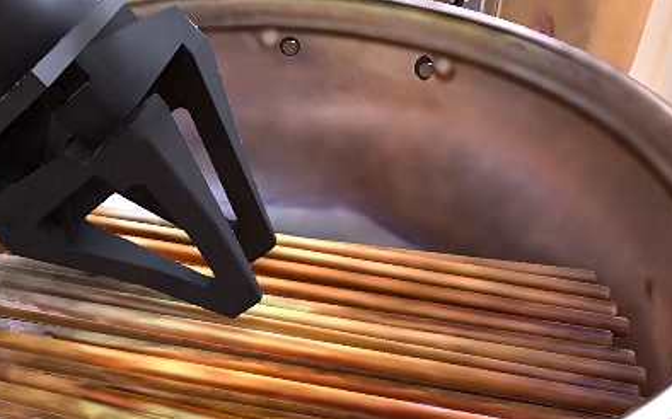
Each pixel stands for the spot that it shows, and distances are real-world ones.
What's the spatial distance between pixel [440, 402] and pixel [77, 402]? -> roughly 11.9 centimeters
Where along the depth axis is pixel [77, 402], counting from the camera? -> roughly 31.8 centimeters
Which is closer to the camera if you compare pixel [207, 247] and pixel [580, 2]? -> pixel [207, 247]
